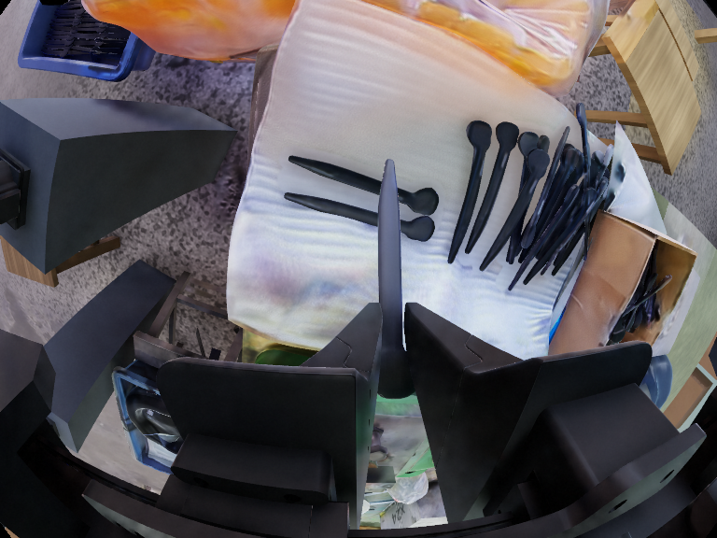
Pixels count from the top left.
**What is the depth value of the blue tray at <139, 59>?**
27.1 cm

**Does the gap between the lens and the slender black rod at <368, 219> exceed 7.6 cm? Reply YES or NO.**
YES

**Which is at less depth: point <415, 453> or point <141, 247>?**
Point <415, 453>

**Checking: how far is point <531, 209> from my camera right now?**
20.2 cm

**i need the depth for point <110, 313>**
53.0 cm

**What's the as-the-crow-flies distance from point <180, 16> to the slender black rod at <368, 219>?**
19.3 cm

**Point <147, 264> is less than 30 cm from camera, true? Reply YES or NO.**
NO

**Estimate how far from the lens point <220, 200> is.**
69.5 cm

